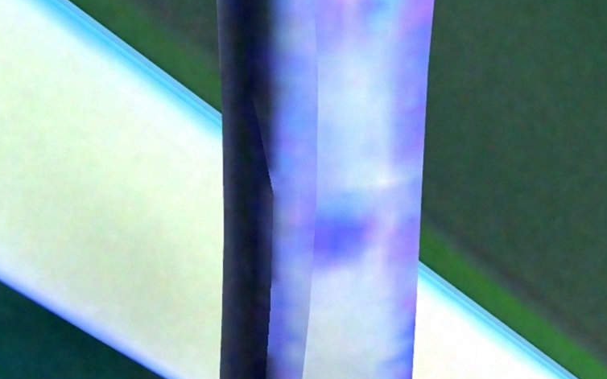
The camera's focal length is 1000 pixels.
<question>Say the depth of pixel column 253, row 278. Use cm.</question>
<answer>7.2</answer>
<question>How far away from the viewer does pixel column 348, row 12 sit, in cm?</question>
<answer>6.1</answer>
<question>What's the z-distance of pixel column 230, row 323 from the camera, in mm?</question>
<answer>78</answer>
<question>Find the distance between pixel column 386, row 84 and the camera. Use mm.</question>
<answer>64</answer>
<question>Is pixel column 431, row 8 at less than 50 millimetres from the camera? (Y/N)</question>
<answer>N</answer>
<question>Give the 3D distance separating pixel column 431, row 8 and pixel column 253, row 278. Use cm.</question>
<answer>2.3</answer>
